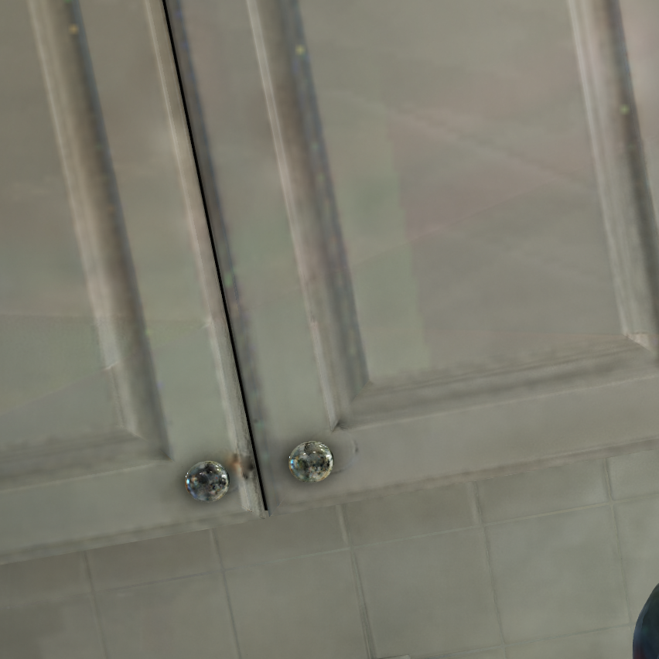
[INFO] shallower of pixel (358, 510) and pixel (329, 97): Pixel (329, 97)
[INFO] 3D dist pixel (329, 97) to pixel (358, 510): 1.7 feet
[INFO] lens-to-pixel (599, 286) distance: 7.4 feet
